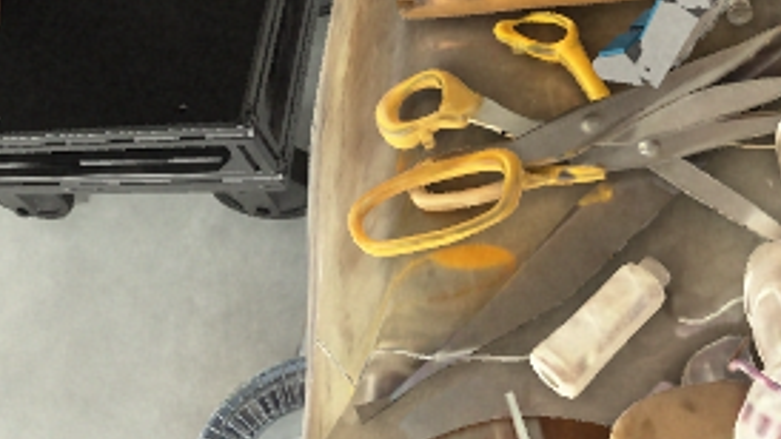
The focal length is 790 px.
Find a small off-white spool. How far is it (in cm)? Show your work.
Pixel: (608, 314)
Opposite edges: (546, 381), (662, 265)
Size in the image = √((662 - 546)² + (381 - 265)²) = 164 px
Real size ≈ 8.5 cm
Distance from the camera = focal length · real size / size in the image = 790 · 8.5 / 164 = 40.9 cm
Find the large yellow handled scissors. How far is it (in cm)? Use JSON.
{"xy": [542, 141], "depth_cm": 44.5}
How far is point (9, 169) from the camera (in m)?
0.773
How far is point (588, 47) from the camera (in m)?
0.504
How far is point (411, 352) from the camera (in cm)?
40.9
